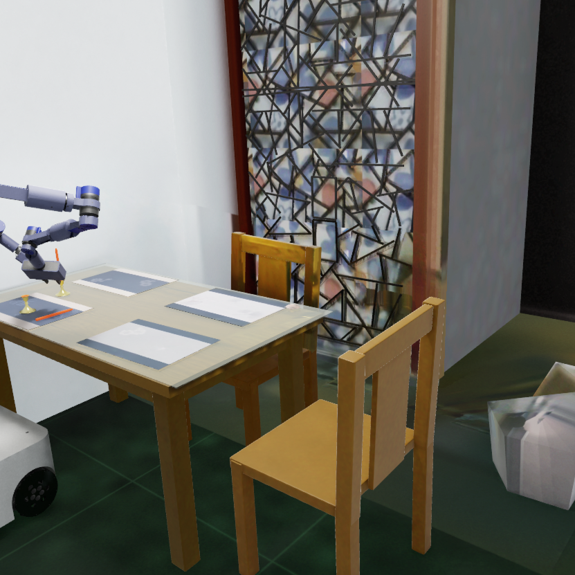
pixel x=23, y=441 observed depth = 2.4 meters
depth offset pixel x=163, y=352 relative to pixel x=360, y=452 = 0.4 meters
camera-nearest of the white placemat at x=247, y=309 and the blue placemat at x=144, y=283 = The white placemat
the wooden chair at x=322, y=450 distance from viewpoint = 2.0 meters
greater camera distance (pixel x=22, y=303, pixel x=322, y=466) = Pixel x=22, y=303
